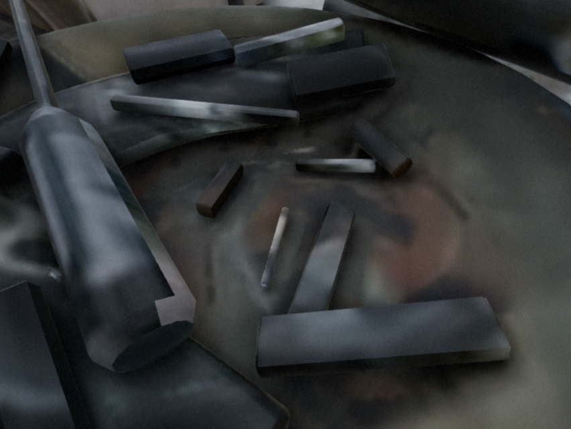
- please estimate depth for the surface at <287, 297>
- About 7.4 centimeters.
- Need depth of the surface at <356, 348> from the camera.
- About 5.3 centimeters.
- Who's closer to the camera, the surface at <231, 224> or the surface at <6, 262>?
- The surface at <6, 262>.
